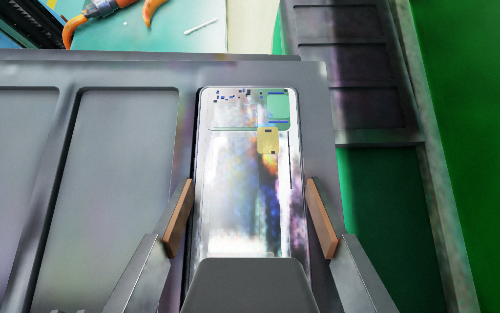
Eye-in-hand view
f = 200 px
Do we move right or left to line up with pixel (375, 56)?
right
How far is pixel (260, 32) beyond where the jaws currently end, along the gripper axis?
18.4 cm
In order to align with pixel (260, 32), should the arm translate left or right?
right
What's the horizontal offset of pixel (218, 124) from the tool tip in this view?
2.4 cm to the left
What is the remaining forward travel for the fingers to reach pixel (218, 124)?
3.9 cm
Still short of pixel (375, 56) after the jaws advance 70 cm straight ahead?
no
